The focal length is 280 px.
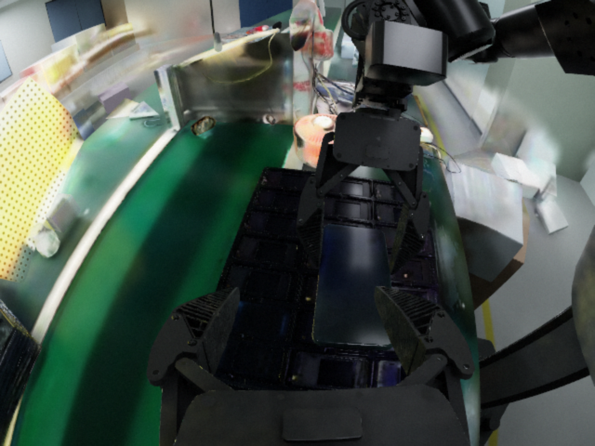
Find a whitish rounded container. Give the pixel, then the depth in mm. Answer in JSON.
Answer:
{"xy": [45, 246], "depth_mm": 487}

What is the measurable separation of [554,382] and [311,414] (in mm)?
637

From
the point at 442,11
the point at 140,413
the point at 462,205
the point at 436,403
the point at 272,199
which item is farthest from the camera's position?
the point at 462,205

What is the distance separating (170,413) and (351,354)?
347 mm

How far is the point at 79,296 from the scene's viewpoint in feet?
1.49

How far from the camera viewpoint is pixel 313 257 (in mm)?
290

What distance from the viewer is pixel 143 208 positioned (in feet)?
2.05

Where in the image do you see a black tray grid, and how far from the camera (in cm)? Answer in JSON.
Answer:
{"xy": [284, 321], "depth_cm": 41.7}

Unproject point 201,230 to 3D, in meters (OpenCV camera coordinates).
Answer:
(-0.210, 0.017, 0.579)

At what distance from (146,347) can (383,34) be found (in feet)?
1.74

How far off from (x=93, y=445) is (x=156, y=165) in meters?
0.73

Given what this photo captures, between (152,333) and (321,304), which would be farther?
(152,333)

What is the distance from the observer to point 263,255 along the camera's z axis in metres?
0.50

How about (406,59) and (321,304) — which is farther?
(321,304)

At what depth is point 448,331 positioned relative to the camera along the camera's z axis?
11.6cm

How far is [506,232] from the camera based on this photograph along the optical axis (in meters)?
0.67

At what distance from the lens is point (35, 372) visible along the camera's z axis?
1.067ft

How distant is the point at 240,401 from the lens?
6.9 cm

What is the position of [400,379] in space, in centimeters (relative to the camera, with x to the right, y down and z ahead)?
(15.3, 23.3, 34.5)
